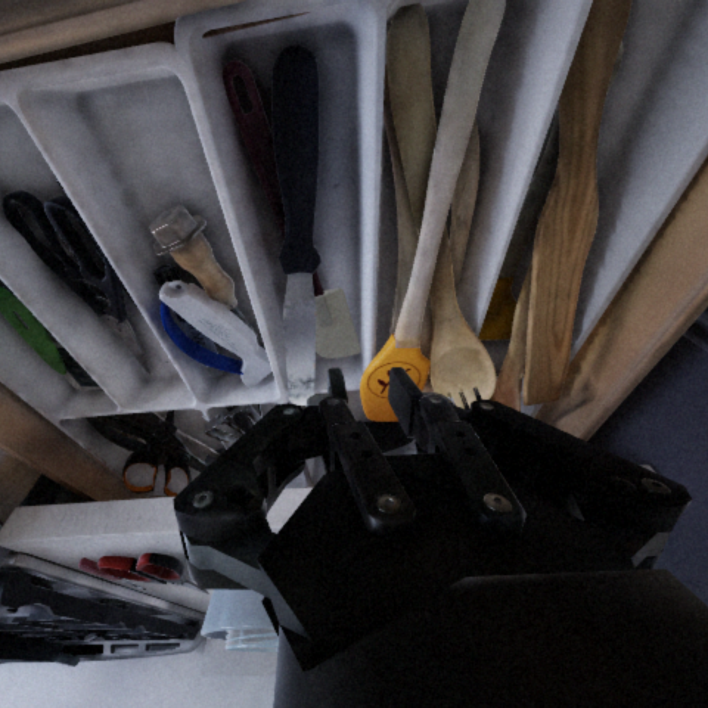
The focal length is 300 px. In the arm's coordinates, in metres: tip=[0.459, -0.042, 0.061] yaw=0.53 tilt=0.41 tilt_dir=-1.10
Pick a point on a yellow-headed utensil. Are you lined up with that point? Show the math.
Yellow-headed utensil: at (401, 342)
Where the gripper would land: (344, 271)
Offset right in the picture ~ 0.047 m
Offset up in the picture ~ -0.039 m
Picture right, in the arm's axes = (cos(yaw), sin(yaw)) = (cos(0.53), sin(0.53)) = (0.863, 0.506)
Picture up, in the arm's axes = (-sin(yaw), cos(yaw)) = (-0.506, 0.863)
Move = offset right * picture right + offset up * picture up = 0.047 * (0.863, 0.506) + (-0.039) * (-0.506, 0.863) = (0.060, -0.010) m
New position = tip + move = (0.459, -0.042) + (0.060, -0.010) = (0.519, -0.052) m
Length of the move = sqrt(0.060**2 + (-0.010)**2) = 0.061 m
Lined up (within 0.02 m)? 0.061 >= 0.02, so no
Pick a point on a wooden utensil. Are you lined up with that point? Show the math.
Wooden utensil: at (573, 230)
Where the gripper would land: (344, 271)
Offset right in the picture ~ 0.160 m
Offset up in the picture ~ 0.045 m
Picture right, in the arm's axes = (cos(yaw), sin(yaw)) = (cos(0.53), sin(0.53)) = (0.863, 0.506)
Picture up, in the arm's axes = (-sin(yaw), cos(yaw)) = (-0.506, 0.863)
Move = offset right * picture right + offset up * picture up = 0.160 * (0.863, 0.506) + 0.045 * (-0.506, 0.863) = (0.115, 0.120) m
New position = tip + move = (0.459, -0.042) + (0.115, 0.120) = (0.574, 0.078) m
Length of the move = sqrt(0.115**2 + 0.120**2) = 0.166 m
Lined up (within 0.02 m)? 0.166 >= 0.02, so no
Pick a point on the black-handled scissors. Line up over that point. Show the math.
Black-handled scissors: at (53, 217)
Where the gripper would land: (344, 271)
Offset right in the picture ~ -0.215 m
Offset up in the picture ~ 0.060 m
Picture right, in the arm's axes = (cos(yaw), sin(yaw)) = (cos(0.53), sin(0.53)) = (0.863, 0.506)
Picture up, in the arm's axes = (-sin(yaw), cos(yaw)) = (-0.506, 0.863)
Move = offset right * picture right + offset up * picture up = -0.215 * (0.863, 0.506) + 0.060 * (-0.506, 0.863) = (-0.216, -0.057) m
New position = tip + move = (0.459, -0.042) + (-0.216, -0.057) = (0.243, -0.099) m
Length of the move = sqrt((-0.216)**2 + (-0.057)**2) = 0.223 m
Lined up already (within 0.02 m)? 0.223 >= 0.02, so no
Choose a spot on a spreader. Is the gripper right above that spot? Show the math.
Spreader: at (291, 115)
Where the gripper would land: (344, 271)
Offset right in the picture ~ -0.040 m
Offset up in the picture ~ 0.114 m
Picture right, in the arm's axes = (cos(yaw), sin(yaw)) = (cos(0.53), sin(0.53)) = (0.863, 0.506)
Picture up, in the arm's axes = (-sin(yaw), cos(yaw)) = (-0.506, 0.863)
Move = offset right * picture right + offset up * picture up = -0.040 * (0.863, 0.506) + 0.114 * (-0.506, 0.863) = (-0.092, 0.078) m
New position = tip + move = (0.459, -0.042) + (-0.092, 0.078) = (0.367, 0.036) m
Length of the move = sqrt((-0.092)**2 + 0.078**2) = 0.121 m
Lined up (within 0.02 m)? 0.121 >= 0.02, so no
